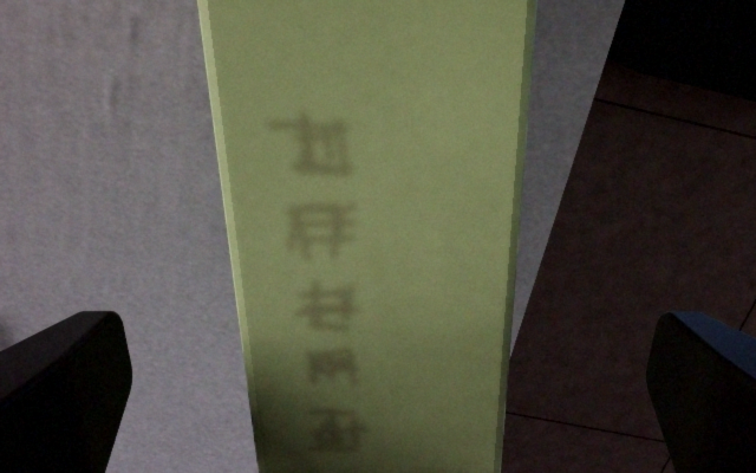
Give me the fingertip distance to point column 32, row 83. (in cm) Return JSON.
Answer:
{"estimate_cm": 19.3}
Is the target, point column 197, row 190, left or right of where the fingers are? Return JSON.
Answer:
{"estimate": "left"}
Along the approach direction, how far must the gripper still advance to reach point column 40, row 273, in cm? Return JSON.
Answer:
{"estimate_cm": 15.2}
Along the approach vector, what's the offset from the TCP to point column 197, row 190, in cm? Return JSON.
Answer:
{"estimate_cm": 15.3}
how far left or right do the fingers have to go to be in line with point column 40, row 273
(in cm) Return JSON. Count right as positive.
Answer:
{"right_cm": -13.0}
